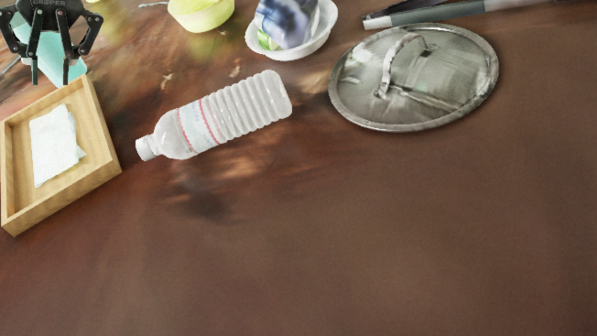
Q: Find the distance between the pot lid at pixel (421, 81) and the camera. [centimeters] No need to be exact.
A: 58 cm
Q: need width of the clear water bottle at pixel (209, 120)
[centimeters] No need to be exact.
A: 6 cm
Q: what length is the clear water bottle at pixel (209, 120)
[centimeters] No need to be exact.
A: 18 cm
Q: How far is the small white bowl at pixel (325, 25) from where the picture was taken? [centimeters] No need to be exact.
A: 73 cm
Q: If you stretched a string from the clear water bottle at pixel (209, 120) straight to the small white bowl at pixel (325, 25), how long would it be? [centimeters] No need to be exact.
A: 25 cm
